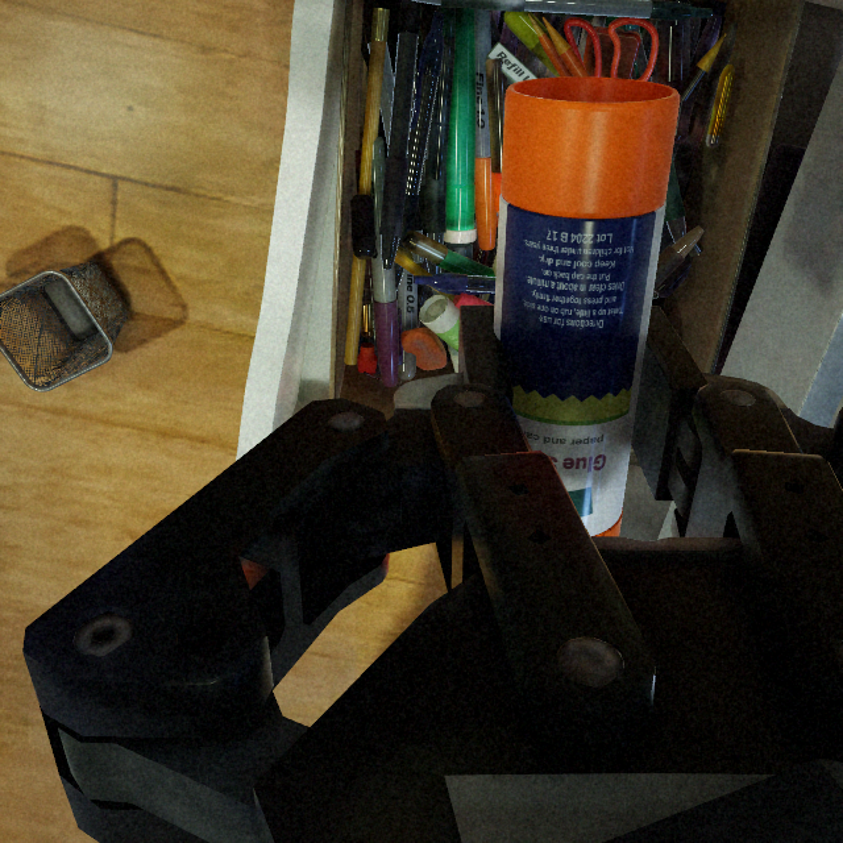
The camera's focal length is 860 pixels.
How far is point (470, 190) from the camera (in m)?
0.463
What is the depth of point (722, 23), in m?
0.451
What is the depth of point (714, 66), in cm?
45.2
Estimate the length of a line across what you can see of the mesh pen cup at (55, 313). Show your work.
Physical span ≈ 10.0 cm
Edge pixels: (36, 274), (85, 372)
Span in the image = √((85 − 36)² + (372 − 274)²) = 110 px
